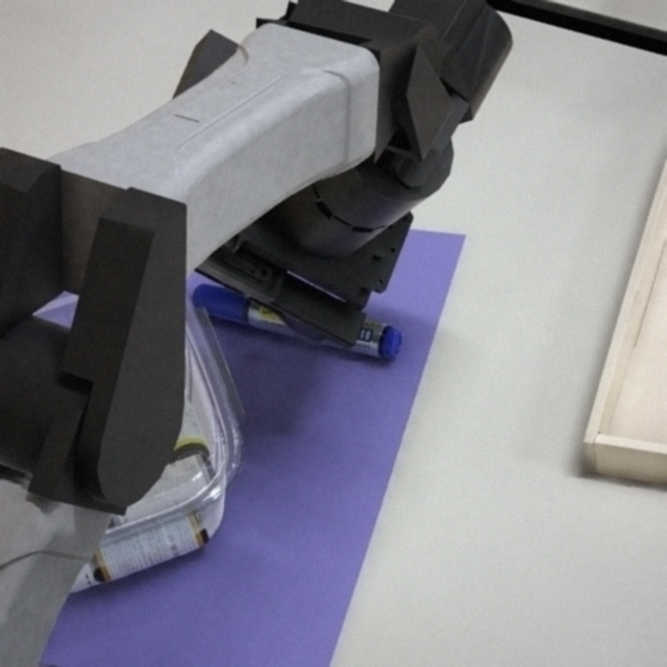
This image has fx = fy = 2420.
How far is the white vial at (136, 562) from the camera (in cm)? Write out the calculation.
Real span ≈ 6.5 cm
Edges: (94, 578), (208, 536)
Apparent span = √((208 − 94)² + (578 − 536)²) = 121 px
Depth = focal length × real span / apparent span = 2420 × 6.5 / 121 = 130.0 cm
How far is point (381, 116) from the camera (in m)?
1.11
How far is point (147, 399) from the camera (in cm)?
96.4
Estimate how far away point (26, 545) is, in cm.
95.0
